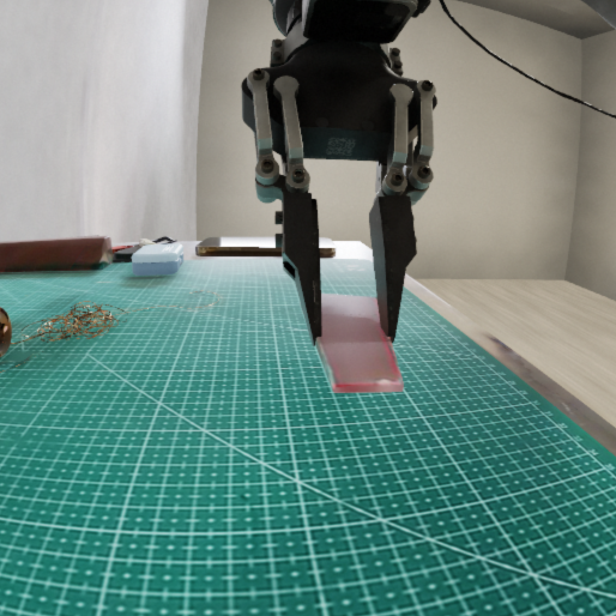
Query: Give me the depth of the black phone @ [255, 245].
Result: Its depth is about 48.0 centimetres.
Query: Find the depth of the long reddish-brown bar @ [61, 249].
Result: About 38.5 centimetres from the camera.
Query: Does the camera see the pale blue earbud case @ [146, 264] at a greater distance than the thin copper wire @ [112, 316]?
Result: yes
Query: Is point [344, 472] nearer to the camera than point [54, 597], or the other way round?
Result: Point [54, 597] is the nearer one.
